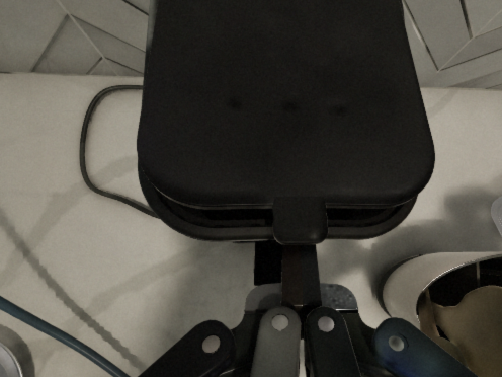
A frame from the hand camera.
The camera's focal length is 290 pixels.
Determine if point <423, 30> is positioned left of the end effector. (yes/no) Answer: no
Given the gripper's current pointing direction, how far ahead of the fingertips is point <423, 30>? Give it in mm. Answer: 293
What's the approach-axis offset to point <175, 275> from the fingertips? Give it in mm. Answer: 146
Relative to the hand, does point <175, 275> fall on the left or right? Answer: left
